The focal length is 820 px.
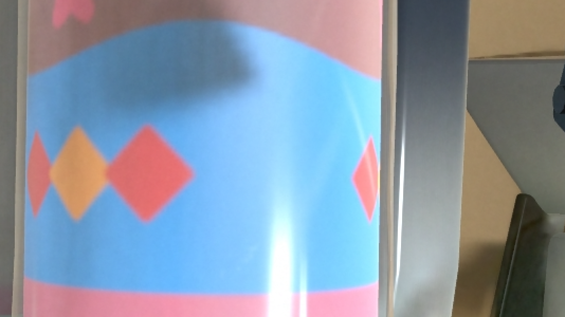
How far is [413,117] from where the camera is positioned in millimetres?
187

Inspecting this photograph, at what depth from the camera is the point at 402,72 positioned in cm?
18.5

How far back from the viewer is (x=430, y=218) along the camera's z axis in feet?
0.624

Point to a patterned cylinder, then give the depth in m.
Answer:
[258,217], 0.124 m

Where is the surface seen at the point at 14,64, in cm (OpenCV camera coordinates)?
(-5.7, -2.0, 16.9)

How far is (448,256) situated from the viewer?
193 millimetres

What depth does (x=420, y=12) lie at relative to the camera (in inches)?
7.33

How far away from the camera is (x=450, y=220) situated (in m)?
0.193

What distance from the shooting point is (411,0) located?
7.28 inches

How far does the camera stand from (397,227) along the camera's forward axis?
186 millimetres
